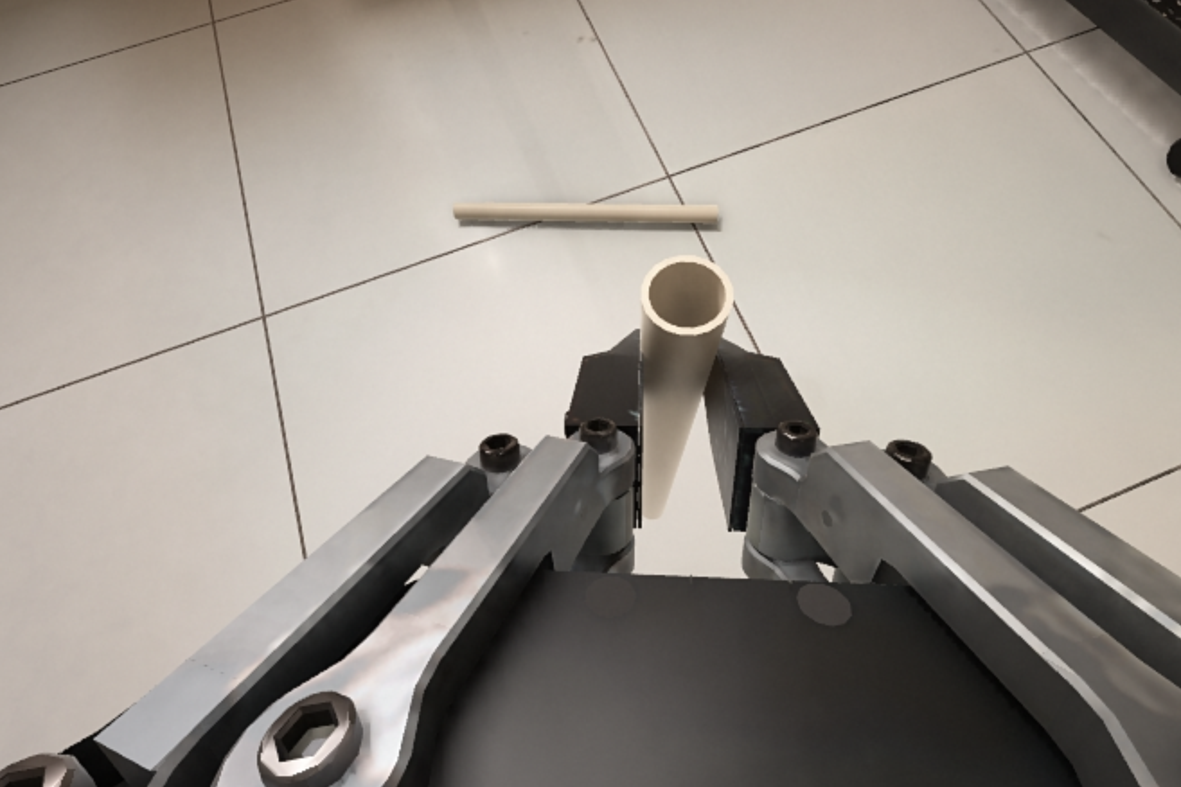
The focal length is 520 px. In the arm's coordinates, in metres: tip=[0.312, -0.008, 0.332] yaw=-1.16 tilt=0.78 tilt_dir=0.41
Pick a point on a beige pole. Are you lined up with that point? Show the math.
Beige pole: pixel (709, 216)
Spot straight below the gripper: (649, 480)
Offset right in the image ≈ 0.054 m
Offset up in the image ≈ 0.242 m
Image right, in the arm's axes = (cos(yaw), sin(yaw)) = (cos(-1.16), sin(-1.16)) = (0.399, -0.917)
Image up, in the arm's axes = (-sin(yaw), cos(yaw)) = (0.917, 0.399)
Move = offset right × image right + offset up × image up = 0.054 × (0.399, -0.917) + 0.242 × (0.917, 0.399) = (0.243, 0.047) m
Target = tip + move = (0.312, -0.008) + (0.243, 0.047) = (0.555, 0.039) m
Distance to move = √(0.243² + 0.047²) = 0.248 m
Lined up (within 0.02 m)? 0.248 ≥ 0.02, so no
